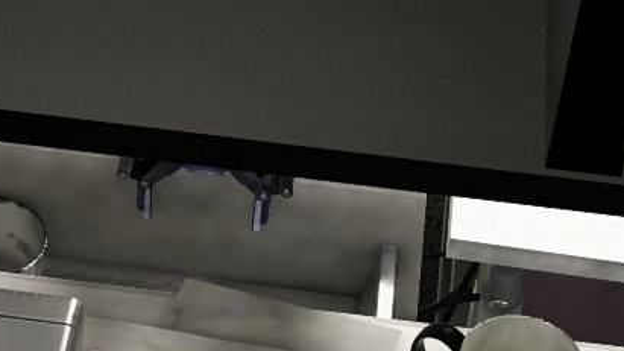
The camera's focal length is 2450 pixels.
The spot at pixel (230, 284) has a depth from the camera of 2.18 m.
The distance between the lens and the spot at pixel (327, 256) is 2.16 m.
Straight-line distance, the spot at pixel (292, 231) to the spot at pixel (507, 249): 0.20 m.
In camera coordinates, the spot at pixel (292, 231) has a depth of 2.14 m.
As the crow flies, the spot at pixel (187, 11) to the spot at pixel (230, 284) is 1.13 m.
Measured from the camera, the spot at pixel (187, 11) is 1.07 m away.
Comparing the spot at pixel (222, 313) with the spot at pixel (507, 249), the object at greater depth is the spot at pixel (507, 249).
